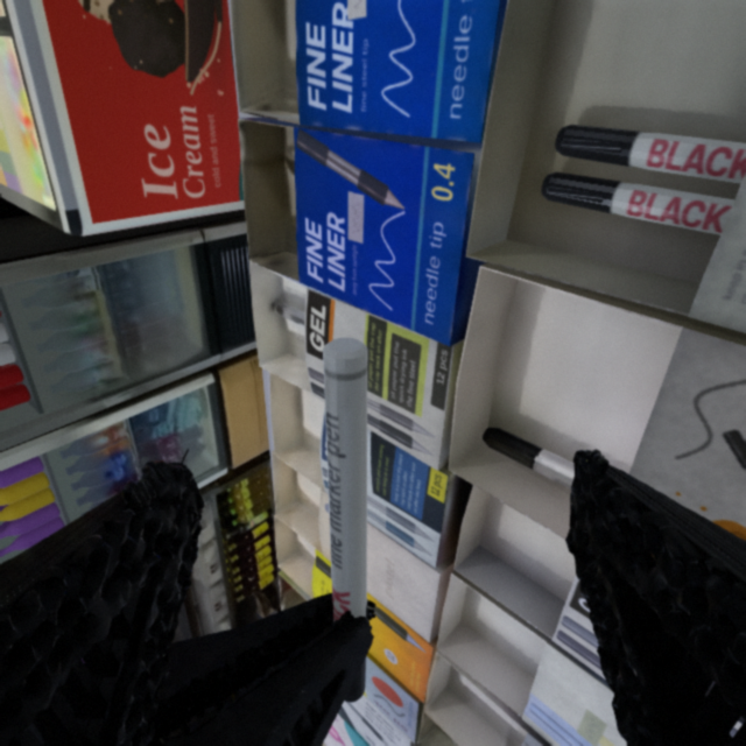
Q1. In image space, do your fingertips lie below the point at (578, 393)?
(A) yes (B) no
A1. A

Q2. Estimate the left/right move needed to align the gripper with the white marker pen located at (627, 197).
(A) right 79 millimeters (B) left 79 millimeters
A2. A

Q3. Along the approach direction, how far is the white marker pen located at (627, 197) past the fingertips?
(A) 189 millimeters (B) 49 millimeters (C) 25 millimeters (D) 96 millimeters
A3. D

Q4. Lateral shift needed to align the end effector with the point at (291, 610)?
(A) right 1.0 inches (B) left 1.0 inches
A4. B

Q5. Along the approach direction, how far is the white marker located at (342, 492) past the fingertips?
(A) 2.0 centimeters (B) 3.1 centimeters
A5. A

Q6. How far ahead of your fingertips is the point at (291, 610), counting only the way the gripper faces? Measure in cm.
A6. 1.7 centimeters

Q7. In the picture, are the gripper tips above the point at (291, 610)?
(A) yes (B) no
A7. A

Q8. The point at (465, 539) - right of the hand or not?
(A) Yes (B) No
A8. A

